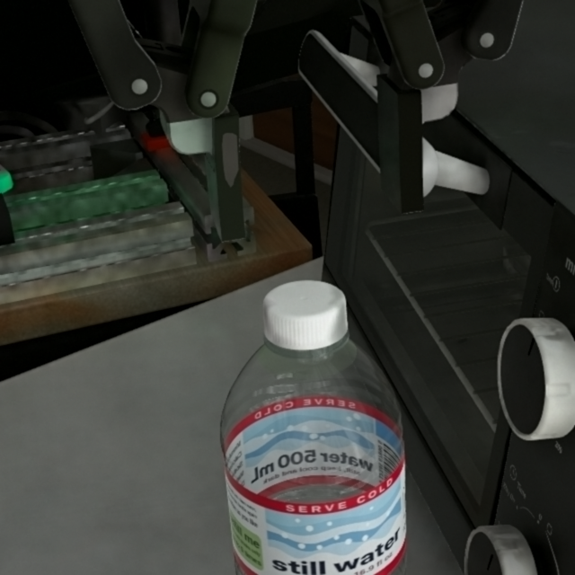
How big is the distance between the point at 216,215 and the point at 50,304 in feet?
1.603

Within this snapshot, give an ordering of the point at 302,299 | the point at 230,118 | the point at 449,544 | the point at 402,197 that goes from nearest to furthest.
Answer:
the point at 230,118 < the point at 402,197 < the point at 302,299 < the point at 449,544

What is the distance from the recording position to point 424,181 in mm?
426

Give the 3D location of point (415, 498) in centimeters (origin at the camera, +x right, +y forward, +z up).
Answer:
(6.6, 57.4, -10.8)

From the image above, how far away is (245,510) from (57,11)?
73.8cm

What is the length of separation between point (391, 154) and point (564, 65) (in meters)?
0.229

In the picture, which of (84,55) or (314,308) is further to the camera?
(84,55)

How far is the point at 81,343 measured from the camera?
82.3cm

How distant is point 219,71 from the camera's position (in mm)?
300

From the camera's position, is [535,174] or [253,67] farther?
[253,67]

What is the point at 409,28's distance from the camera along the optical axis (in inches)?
12.06

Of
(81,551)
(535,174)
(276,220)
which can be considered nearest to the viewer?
(535,174)

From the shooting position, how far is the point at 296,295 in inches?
14.21

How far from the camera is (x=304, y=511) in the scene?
1.179 feet

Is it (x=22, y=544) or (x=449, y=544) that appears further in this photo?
(x=22, y=544)

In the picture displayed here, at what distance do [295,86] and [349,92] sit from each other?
457 mm

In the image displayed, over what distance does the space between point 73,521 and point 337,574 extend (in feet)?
0.787

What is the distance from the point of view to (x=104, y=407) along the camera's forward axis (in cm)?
66.7

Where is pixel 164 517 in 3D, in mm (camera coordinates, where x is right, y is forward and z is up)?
(-63, 572, -118)

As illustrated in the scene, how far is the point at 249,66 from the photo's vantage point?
3.891ft

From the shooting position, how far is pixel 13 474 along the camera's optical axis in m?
0.613

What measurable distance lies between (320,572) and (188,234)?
473 millimetres

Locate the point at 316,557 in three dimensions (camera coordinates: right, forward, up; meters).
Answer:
(0.010, 0.368, -0.089)
